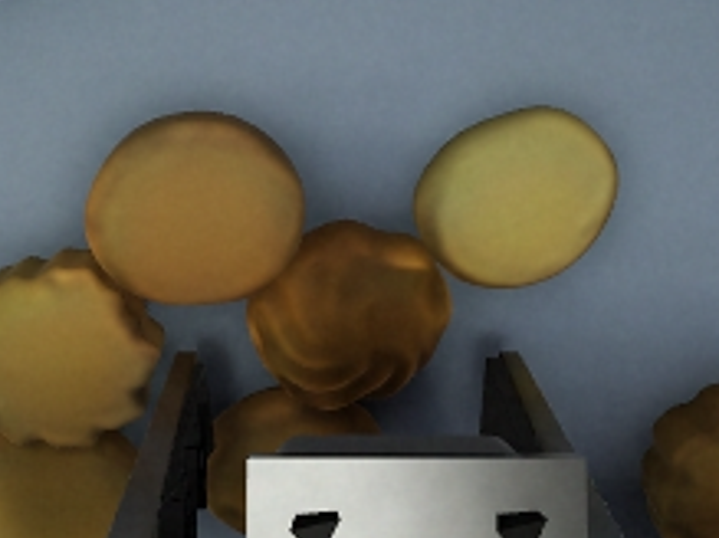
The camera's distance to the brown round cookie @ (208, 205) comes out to 17.1 cm.
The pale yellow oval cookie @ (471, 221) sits 18.1 cm from the camera.
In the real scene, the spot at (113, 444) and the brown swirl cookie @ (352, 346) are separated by 6.2 cm, point to point.
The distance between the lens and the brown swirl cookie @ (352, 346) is 18.3 cm.
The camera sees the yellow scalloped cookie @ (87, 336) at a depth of 17.9 cm.
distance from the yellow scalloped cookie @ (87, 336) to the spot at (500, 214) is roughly 8.9 cm
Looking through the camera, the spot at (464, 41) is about 17.2 cm away.
